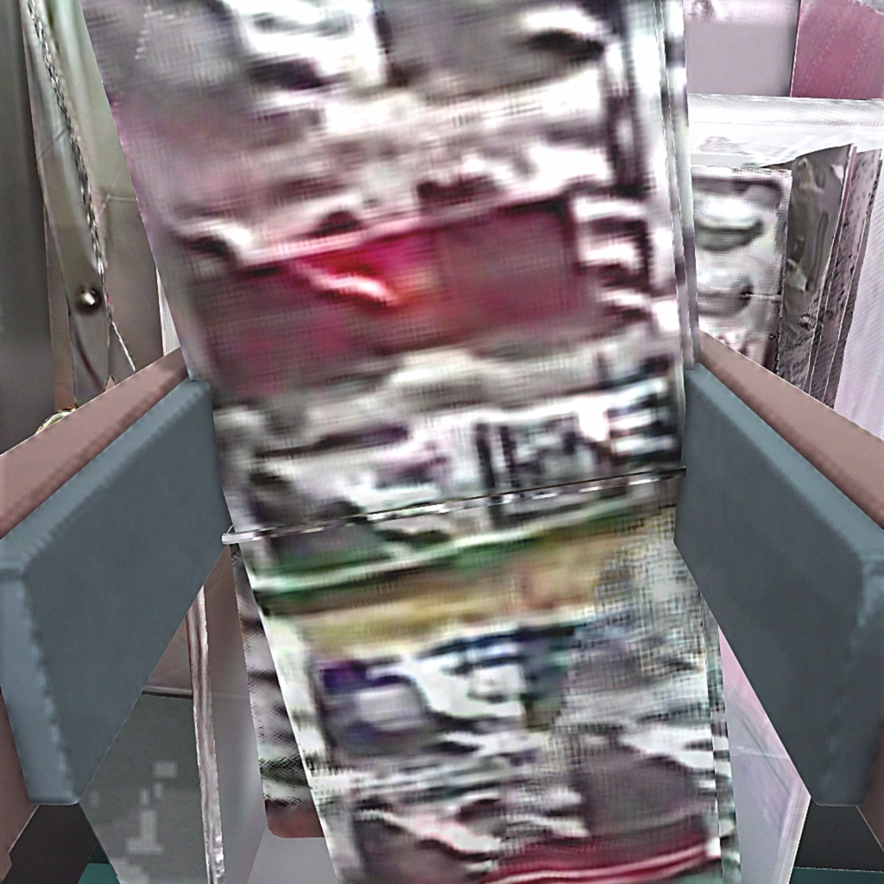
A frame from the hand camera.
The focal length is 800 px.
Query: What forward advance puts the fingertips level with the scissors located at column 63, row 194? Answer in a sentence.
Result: Moving straight along its axis, the tool tip reaches the level of the scissors located at column 63, row 194 after 0.150 meters.
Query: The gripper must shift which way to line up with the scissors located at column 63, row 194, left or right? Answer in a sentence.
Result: To grasp the scissors located at column 63, row 194, the jaws have to slide left.
